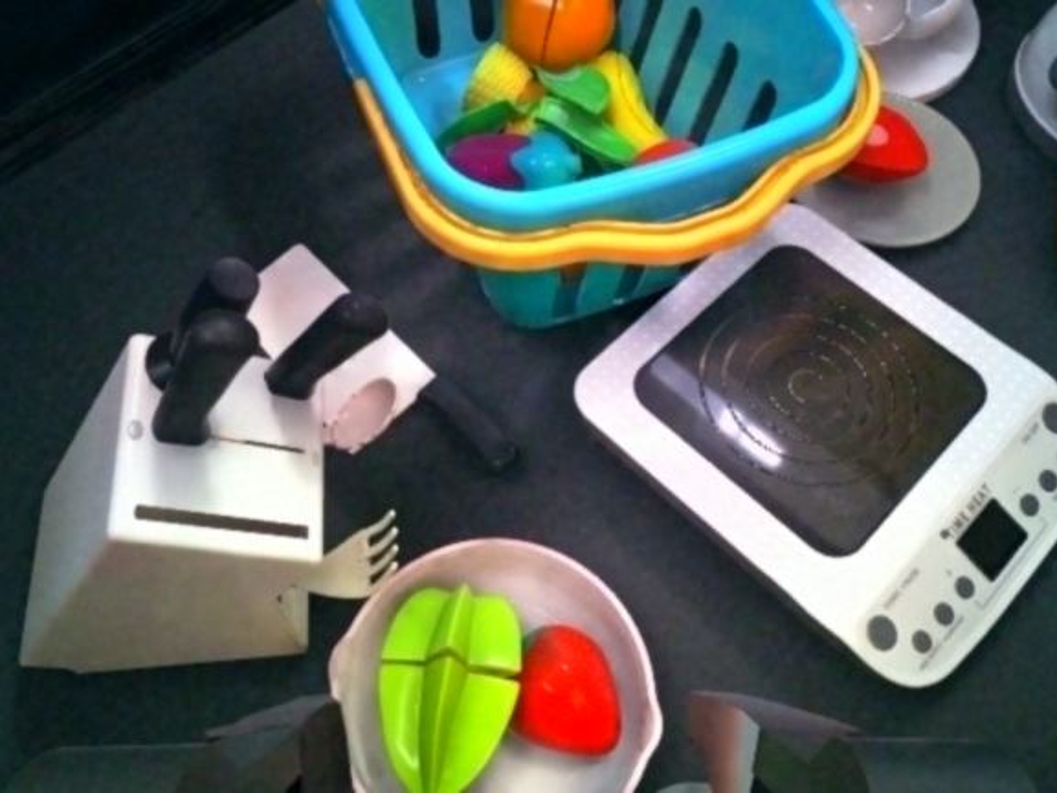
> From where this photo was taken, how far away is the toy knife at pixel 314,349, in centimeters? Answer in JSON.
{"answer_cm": 29.6}
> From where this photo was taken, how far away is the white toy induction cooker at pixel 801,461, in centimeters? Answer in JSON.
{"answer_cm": 39.5}
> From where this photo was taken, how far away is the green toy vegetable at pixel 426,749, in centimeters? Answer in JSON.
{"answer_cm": 33.6}
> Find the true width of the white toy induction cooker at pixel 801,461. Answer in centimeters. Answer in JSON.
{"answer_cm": 18.3}
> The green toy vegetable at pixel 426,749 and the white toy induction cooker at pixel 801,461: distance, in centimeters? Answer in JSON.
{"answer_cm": 18.3}
